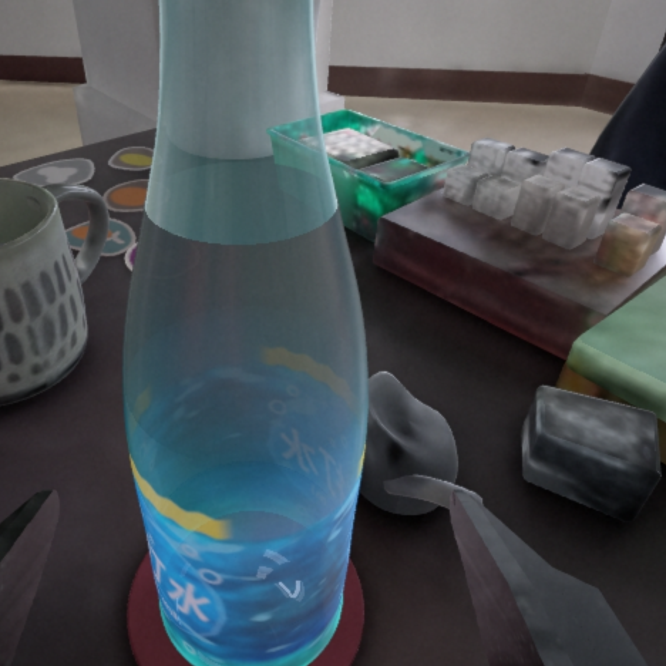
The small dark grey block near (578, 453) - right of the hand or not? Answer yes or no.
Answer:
Yes.
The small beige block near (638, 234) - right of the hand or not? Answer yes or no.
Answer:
Yes.
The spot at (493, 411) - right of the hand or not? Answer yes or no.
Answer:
Yes.
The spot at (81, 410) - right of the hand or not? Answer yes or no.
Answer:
No.
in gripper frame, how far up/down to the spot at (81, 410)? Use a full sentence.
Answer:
The gripper's vertical error to the spot at (81, 410), expressed in its own frame, is 7.3 cm down.
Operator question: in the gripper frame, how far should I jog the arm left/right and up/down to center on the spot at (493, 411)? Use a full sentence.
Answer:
Aligning the claw with the spot at (493, 411) in gripper coordinates takes 12.4 cm right and 7.3 cm down.
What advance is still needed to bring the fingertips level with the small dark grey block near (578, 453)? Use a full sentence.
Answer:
To be level with the small dark grey block near (578, 453), the gripper must still advance 10.0 cm.
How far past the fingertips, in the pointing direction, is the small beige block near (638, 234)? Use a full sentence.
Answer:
Depth-wise, along the approach, the small beige block near (638, 234) lies in front of the fingers by 21.4 cm.
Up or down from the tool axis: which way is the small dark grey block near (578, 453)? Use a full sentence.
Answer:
In the end effector's frame, the vertical direction toward the small dark grey block near (578, 453) is down.
